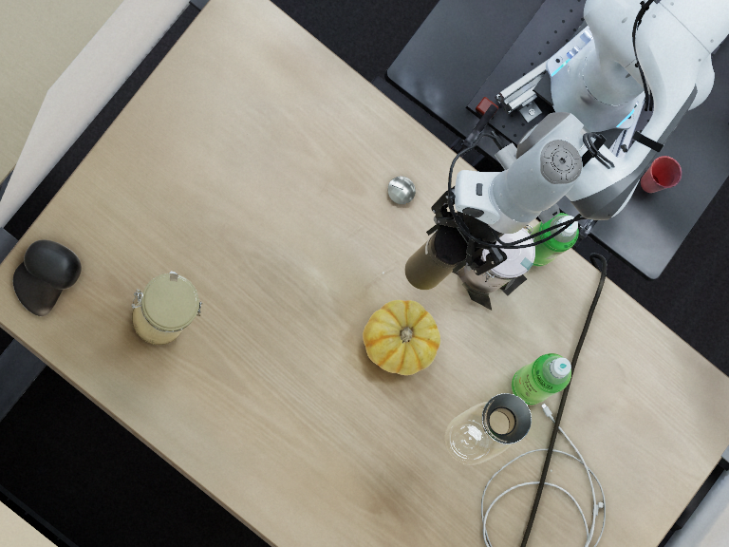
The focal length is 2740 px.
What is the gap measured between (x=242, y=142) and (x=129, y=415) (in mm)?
507

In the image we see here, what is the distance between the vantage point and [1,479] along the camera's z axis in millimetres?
5269

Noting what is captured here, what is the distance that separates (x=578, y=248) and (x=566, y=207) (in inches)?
26.41

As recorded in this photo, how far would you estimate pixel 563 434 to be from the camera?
4666mm

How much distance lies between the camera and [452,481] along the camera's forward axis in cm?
461.3

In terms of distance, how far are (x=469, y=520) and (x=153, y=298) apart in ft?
2.21

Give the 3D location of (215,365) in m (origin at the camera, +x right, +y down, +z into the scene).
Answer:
(-0.247, 0.152, 4.563)

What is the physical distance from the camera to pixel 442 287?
4676 millimetres

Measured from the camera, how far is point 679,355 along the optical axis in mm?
4745

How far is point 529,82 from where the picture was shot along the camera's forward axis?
4.84m

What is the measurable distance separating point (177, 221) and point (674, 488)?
96.4 cm

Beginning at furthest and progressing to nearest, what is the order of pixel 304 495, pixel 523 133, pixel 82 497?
pixel 82 497 > pixel 523 133 > pixel 304 495

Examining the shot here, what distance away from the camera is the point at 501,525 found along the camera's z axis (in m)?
4.62

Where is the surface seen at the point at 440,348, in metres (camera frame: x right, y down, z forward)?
(0.130, 0.126, 4.654)

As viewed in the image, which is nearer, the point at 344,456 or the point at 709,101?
the point at 344,456

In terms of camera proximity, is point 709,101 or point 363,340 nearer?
point 363,340

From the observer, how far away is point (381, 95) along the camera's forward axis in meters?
4.72

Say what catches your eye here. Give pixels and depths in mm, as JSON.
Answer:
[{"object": "red cup", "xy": [663, 179], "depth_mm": 4882}, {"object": "yellow pumpkin", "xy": [403, 345], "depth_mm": 4572}, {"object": "green bottle", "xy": [536, 381], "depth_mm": 4521}, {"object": "metallic flared collar", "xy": [516, 405], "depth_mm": 4410}]
